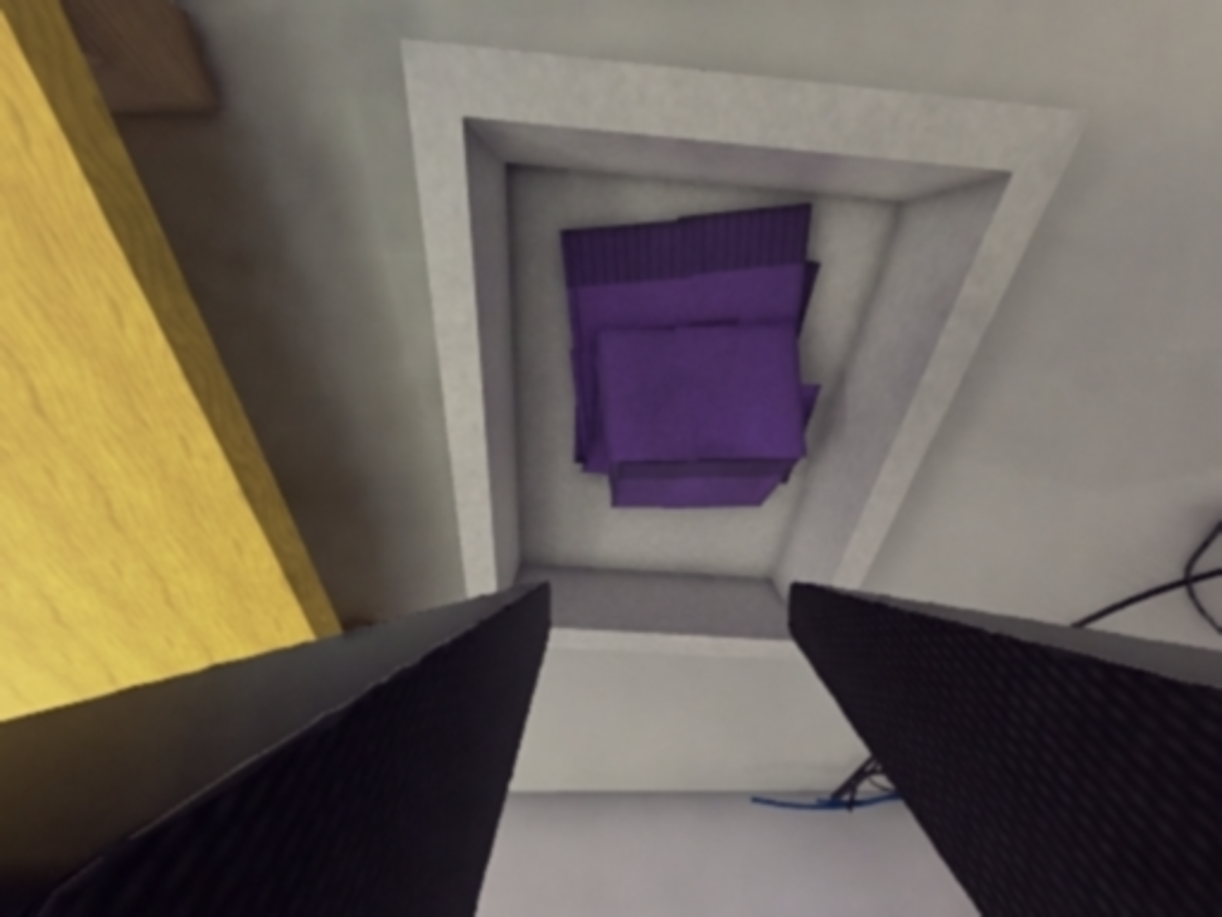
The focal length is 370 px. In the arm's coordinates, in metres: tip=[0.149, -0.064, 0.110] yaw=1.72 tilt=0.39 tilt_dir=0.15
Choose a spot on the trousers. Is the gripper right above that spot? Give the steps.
Trousers: pixel (645, 373)
Spot straight below the gripper: (632, 397)
Error right in the image ≈ 0.008 m
Error up in the image ≈ 0.013 m
Image right, in the arm's axes = (cos(yaw), sin(yaw)) = (cos(1.72), sin(1.72)) = (-0.149, 0.989)
Image up, in the arm's axes = (-sin(yaw), cos(yaw)) = (-0.989, -0.149)
Move = error right × image right + error up × image up = 0.008 × (-0.149, 0.989) + 0.013 × (-0.989, -0.149) = (-0.014, 0.006) m
Target = tip + move = (0.149, -0.064) + (-0.014, 0.006) = (0.135, -0.058) m
Length of the move = √((-0.014)² + 0.006²) = 0.015 m
Lined up (within 0.02 m)? 0.015 < 0.02, so yes
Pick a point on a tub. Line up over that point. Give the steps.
Tub: pixel (879, 220)
Spot straight below the gripper: (632, 397)
Error right in the image ≈ 0.152 m
Error up in the image ≈ 0.099 m
Image right, in the arm's axes = (cos(yaw), sin(yaw)) = (cos(1.72), sin(1.72)) = (-0.149, 0.989)
Image up, in the arm's axes = (-sin(yaw), cos(yaw)) = (-0.989, -0.149)
Move = error right × image right + error up × image up = 0.152 × (-0.149, 0.989) + 0.099 × (-0.989, -0.149) = (-0.121, 0.136) m
Target = tip + move = (0.149, -0.064) + (-0.121, 0.136) = (0.028, 0.072) m
Length of the move = √((-0.121)² + 0.136²) = 0.182 m
Already lined up (within 0.02 m)? 0.182 ≥ 0.02, so no
